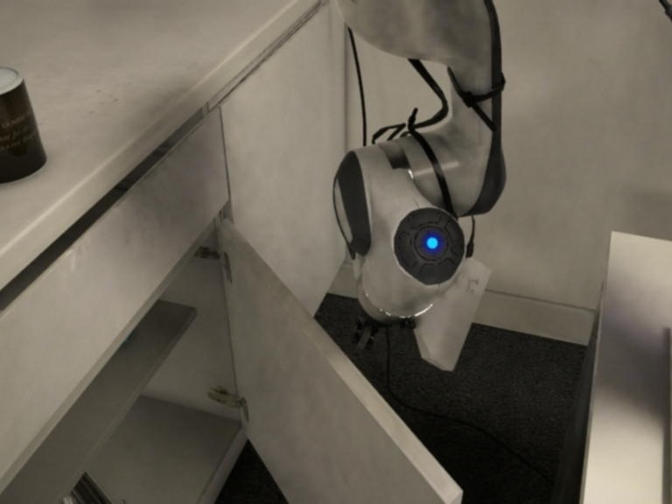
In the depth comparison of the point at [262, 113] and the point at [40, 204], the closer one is the point at [40, 204].
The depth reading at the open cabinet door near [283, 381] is 111 cm.
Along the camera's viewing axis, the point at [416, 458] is 79 cm out.
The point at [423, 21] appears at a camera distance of 57 cm.
